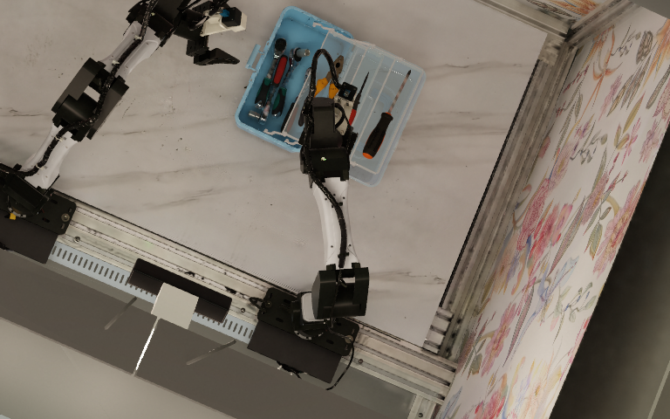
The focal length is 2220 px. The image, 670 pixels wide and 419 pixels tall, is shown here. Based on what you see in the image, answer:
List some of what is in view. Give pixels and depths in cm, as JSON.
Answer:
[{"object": "socket wrench", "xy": [294, 51], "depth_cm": 448.0}]

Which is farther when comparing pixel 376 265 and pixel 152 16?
pixel 376 265

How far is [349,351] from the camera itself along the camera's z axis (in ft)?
14.523

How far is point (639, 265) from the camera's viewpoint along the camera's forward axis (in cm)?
402.6

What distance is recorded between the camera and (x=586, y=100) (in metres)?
4.369

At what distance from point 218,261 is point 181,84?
0.364 metres

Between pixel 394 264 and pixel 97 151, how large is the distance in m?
0.639

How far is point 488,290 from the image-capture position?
4.504 metres

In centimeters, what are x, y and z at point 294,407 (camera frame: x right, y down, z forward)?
(-4.6, 22.3, 251.4)

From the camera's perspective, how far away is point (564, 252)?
13.051 feet

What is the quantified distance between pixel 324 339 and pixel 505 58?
696 millimetres

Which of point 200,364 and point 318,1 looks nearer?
point 200,364

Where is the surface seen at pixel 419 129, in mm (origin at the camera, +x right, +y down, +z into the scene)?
(172, -163, 4532)

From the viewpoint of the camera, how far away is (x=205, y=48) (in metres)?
4.293

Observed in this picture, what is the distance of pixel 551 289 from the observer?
3952 mm

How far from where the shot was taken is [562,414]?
4.119m

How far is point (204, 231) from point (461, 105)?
0.590m
